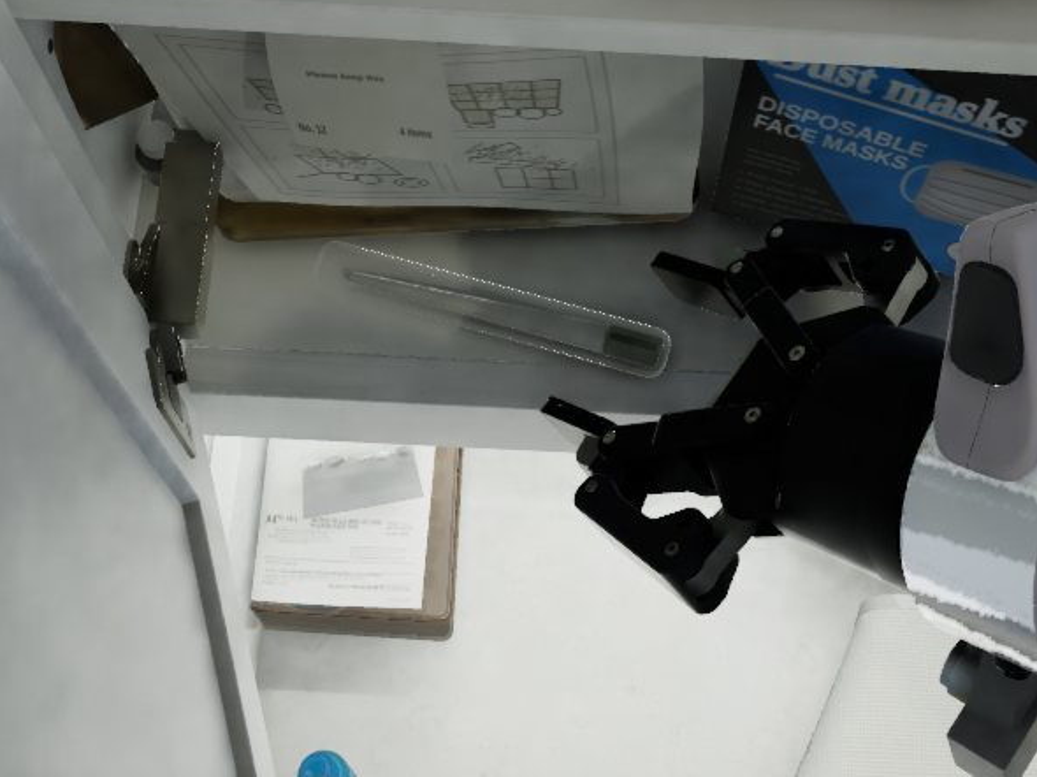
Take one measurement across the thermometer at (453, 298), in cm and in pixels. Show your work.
Real span ≈ 14.0 cm
Opposite edges: (316, 261), (667, 356)
Span in pixels = √((667 - 316)² + (356 - 261)²) = 364 px
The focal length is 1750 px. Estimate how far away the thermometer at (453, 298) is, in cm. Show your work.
Distance from the camera = focal length · real span / span in pixels = 1750 · 14.0 / 364 = 67.3 cm
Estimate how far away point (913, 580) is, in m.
0.48
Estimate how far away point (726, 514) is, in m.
0.55
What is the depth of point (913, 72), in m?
0.57
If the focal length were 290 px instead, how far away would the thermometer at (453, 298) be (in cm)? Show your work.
Distance from the camera = focal length · real span / span in pixels = 290 · 14.0 / 364 = 11.2 cm
